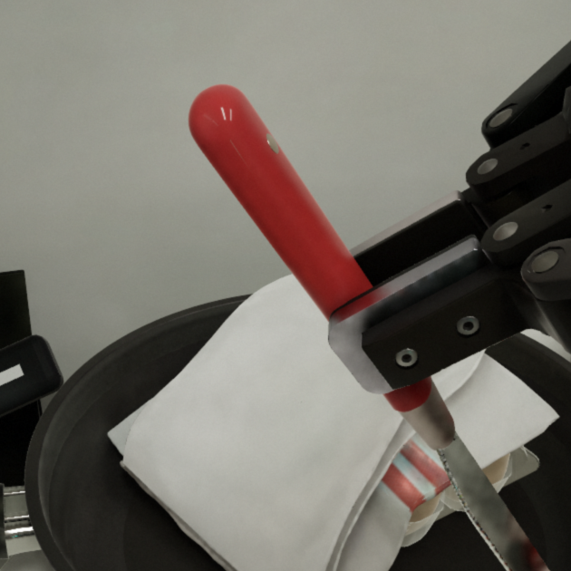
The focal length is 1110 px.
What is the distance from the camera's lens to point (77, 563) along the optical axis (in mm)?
543

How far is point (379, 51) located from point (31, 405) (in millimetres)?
385

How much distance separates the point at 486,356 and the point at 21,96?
0.379 m

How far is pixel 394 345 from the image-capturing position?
0.223m

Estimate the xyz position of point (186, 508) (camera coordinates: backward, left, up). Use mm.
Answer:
(-567, 51, -114)

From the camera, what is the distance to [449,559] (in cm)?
56.9

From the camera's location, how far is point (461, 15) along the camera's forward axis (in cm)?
82.0

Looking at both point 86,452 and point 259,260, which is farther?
point 259,260

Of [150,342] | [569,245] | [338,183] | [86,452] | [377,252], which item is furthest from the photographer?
[338,183]

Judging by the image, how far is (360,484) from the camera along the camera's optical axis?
1.704 feet

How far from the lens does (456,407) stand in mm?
551

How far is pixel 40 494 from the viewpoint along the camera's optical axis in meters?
0.531

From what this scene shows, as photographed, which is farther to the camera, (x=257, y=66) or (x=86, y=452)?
(x=257, y=66)

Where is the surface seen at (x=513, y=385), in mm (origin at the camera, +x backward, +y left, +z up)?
(-552, -114, -50)

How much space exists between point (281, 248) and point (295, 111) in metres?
0.604

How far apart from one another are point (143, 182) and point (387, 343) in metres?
0.610

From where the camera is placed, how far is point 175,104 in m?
0.791
